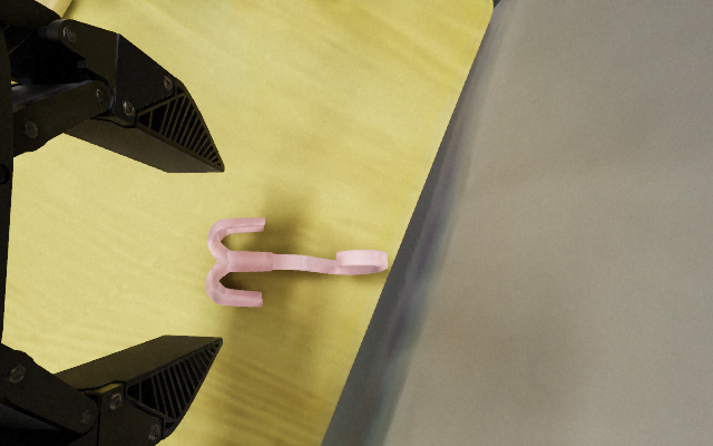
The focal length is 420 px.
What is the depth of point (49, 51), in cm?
10.3
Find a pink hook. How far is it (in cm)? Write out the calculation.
Position in the image: (224, 259)
Endpoints: (217, 261), (387, 266)
Size in the image = √((387 - 217)² + (266 - 261)²) = 170 px
Real size ≈ 10.4 cm
Distance = focal length · real size / size in the image = 420 · 10.4 / 170 = 25.7 cm
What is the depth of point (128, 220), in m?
0.274
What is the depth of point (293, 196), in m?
0.299
